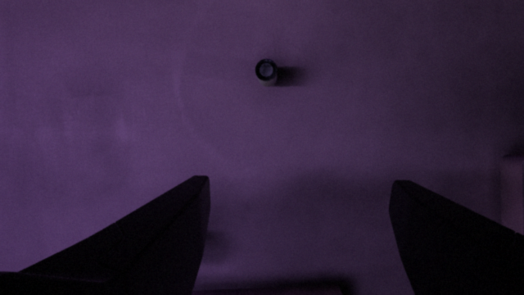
Q1. How much higher or lower than the tool line is pixel [43, 35], as seen by the wrist camera? (in centimetres) Leave out the unit. Use signs: + is up.
A1. 3.4

Q2. Is the target, pixel [39, 174], left or right of where the fingers are?
A2. left

Q3. For pixel [43, 35], what's the left/right correction for the gripper? (in centimetres) Leave out the unit. Use signs: + is right.
A3. -9.9

Q4. How far should you strafe to line up with pixel [75, 215]? (in centimetres) Leave out the unit. Use signs: + is right.
A4. -8.7

Q5. how much up/down does the arm need to go, in the gripper's own frame, to face pixel [75, 215] straight on
(in centimetres) Leave out the unit. Count up as positive.
A5. -3.3

Q6. how far ahead along the gripper direction is pixel [75, 215]
(in centimetres) Leave out the unit.
A6. 3.9

